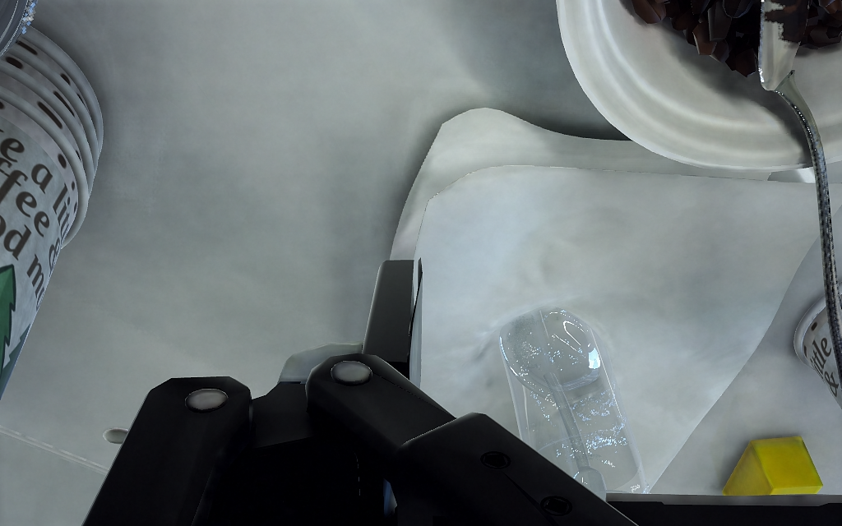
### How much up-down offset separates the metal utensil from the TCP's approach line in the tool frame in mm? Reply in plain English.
Jog 23 mm up.

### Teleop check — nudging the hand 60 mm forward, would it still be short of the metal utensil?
yep

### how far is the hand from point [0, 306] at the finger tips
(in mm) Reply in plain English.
162 mm, roughly.

